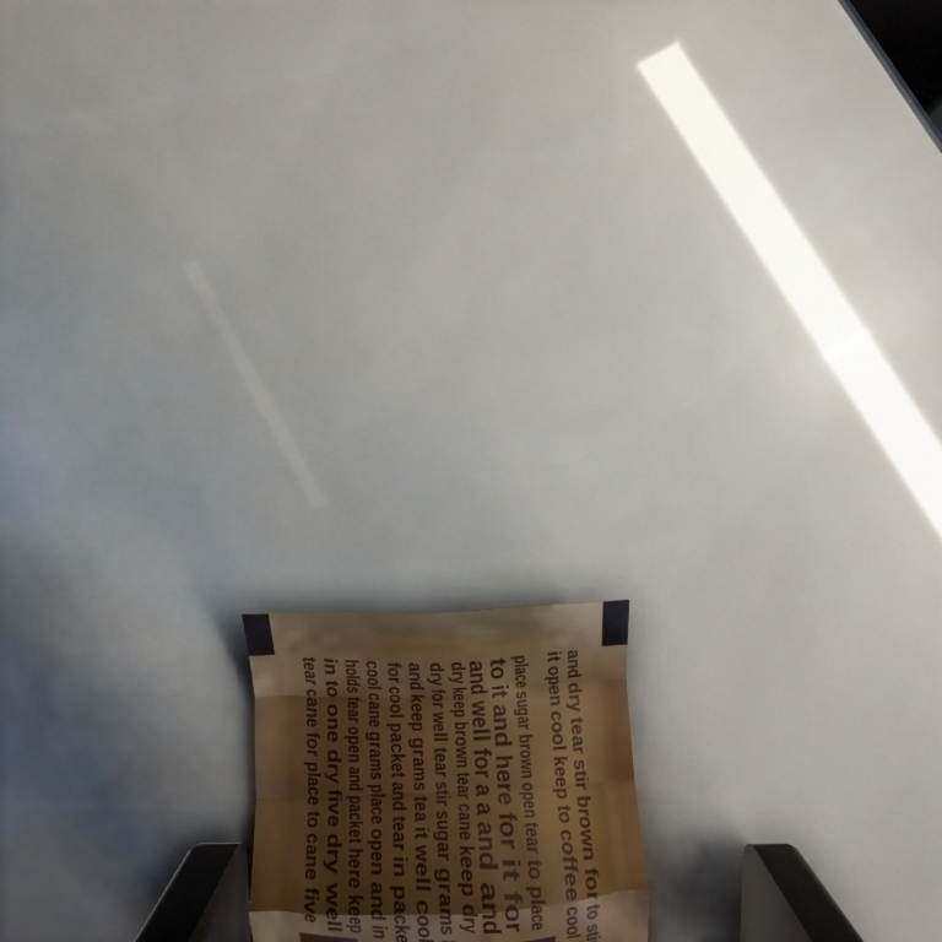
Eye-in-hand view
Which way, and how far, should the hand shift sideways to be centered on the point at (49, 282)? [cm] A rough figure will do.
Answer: 7 centimetres left
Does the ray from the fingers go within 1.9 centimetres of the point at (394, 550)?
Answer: no
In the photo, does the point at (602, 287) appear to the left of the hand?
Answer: no
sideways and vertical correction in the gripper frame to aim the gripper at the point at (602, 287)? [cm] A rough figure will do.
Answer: 2 centimetres right, 8 centimetres up
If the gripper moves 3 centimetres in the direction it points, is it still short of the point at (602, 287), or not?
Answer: no
